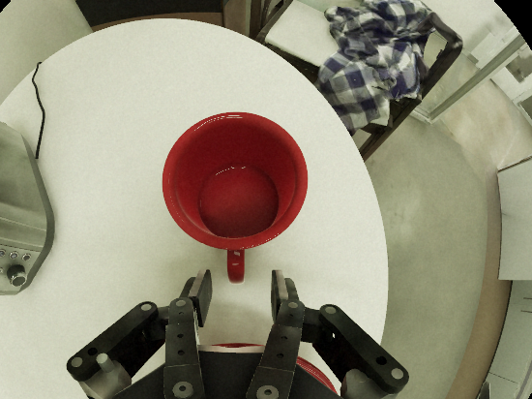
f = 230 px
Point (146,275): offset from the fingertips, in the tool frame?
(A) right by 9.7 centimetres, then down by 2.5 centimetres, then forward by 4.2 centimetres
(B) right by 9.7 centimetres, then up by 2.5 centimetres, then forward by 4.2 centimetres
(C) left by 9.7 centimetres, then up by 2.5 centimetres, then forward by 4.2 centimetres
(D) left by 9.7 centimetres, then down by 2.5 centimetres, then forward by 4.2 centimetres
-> D
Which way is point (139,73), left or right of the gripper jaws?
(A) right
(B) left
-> B
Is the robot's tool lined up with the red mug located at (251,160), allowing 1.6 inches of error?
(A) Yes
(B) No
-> B
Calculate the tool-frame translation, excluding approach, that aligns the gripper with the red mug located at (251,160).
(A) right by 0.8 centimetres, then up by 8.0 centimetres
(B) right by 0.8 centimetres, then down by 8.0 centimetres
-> A
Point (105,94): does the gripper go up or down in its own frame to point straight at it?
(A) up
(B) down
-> A
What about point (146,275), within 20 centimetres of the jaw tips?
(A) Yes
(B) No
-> A
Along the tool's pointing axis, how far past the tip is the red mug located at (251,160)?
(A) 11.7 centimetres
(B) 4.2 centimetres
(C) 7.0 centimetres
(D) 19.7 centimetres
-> C
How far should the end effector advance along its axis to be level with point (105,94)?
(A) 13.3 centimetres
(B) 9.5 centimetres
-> A
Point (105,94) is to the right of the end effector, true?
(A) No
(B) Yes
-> A
